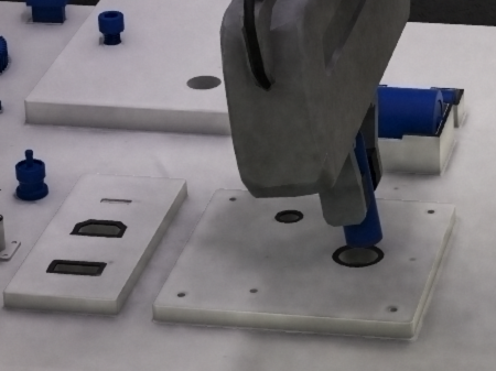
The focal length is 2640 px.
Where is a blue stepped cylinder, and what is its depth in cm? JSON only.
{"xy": [30, 191], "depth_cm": 120.5}
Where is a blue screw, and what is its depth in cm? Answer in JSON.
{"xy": [110, 26], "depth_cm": 133.1}
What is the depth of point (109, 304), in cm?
110.1
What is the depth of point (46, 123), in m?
1.279
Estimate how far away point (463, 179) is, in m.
1.217
